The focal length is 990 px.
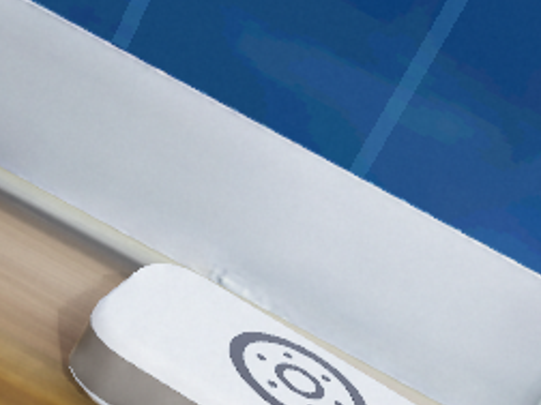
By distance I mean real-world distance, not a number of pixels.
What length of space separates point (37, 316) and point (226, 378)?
5.2 centimetres

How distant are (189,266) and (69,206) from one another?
41 mm

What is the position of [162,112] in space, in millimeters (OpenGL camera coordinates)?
(-32, 26, -286)

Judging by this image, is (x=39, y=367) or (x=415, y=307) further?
(x=415, y=307)

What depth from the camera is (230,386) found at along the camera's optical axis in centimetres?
20.4

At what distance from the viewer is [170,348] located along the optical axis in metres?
0.205

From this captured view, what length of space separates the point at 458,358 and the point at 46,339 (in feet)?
0.432

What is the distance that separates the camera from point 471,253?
288 mm

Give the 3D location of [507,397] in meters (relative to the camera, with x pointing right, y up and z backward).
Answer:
(0.071, -0.059, -0.299)

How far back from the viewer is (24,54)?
0.285 metres

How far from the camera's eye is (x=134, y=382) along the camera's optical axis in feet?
0.663

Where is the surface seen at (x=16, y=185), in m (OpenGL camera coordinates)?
(-0.075, 0.005, -0.289)

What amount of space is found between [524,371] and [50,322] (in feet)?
0.477

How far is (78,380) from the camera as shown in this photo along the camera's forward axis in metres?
0.207

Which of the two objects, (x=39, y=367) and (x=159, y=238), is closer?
(x=39, y=367)

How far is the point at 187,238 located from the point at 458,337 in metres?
0.086

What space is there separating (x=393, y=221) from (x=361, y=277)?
2.0 cm

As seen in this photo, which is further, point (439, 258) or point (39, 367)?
point (439, 258)

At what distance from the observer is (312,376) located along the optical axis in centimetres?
22.7

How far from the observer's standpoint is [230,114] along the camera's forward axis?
11.18 inches

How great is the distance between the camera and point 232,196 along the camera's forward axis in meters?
0.291
